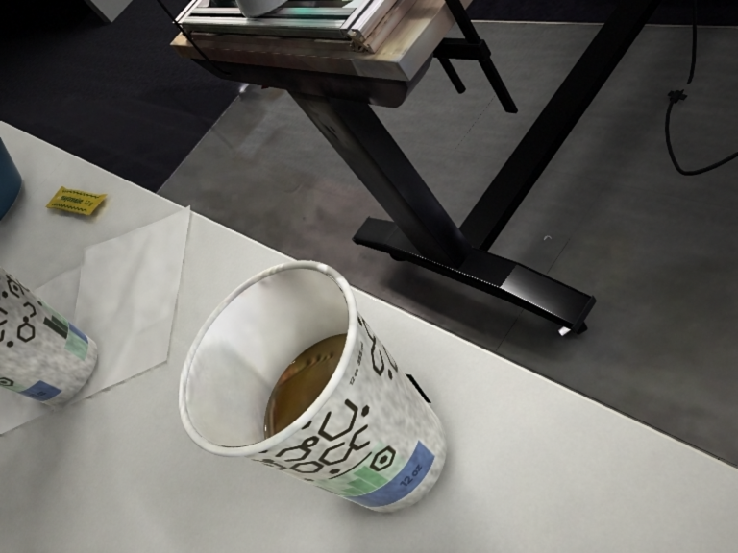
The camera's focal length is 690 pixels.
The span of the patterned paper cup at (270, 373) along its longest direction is one hundred twenty-two millimetres.
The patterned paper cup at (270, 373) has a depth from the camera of three hundred thirty-eight millimetres.
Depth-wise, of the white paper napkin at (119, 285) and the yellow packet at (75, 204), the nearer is the white paper napkin.
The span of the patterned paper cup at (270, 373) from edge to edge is eighty millimetres.
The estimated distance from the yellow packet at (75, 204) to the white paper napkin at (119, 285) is one hundred eighty-six millimetres.
